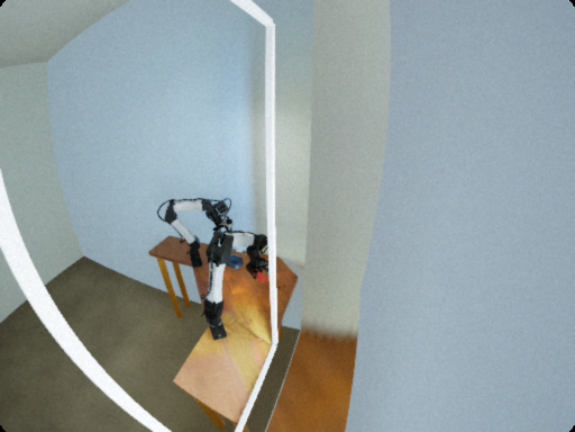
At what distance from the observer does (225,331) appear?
1044mm

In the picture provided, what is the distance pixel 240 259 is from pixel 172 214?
21.04 inches

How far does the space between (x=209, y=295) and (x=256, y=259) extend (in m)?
0.332

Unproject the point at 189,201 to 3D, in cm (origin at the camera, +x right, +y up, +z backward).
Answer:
(-60.1, 8.6, -141.3)

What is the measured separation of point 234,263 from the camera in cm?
156.0

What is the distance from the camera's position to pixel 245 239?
44.86 inches

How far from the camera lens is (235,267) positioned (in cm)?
152.2

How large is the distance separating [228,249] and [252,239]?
0.188 metres

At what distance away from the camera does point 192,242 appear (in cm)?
150.4

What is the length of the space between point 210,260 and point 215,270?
0.053 m

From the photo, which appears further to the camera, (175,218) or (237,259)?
(237,259)

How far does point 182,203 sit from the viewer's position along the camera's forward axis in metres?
1.391

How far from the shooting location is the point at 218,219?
4.875 feet

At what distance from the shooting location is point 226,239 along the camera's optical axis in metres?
1.006

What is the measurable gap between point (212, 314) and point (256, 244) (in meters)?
0.408

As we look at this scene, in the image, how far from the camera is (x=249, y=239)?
1166mm

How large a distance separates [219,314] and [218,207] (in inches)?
27.10

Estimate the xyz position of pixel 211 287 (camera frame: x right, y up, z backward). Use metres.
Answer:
(-0.334, -0.314, -1.013)

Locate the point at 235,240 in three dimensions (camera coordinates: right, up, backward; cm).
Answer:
(-23.1, -10.7, -106.5)
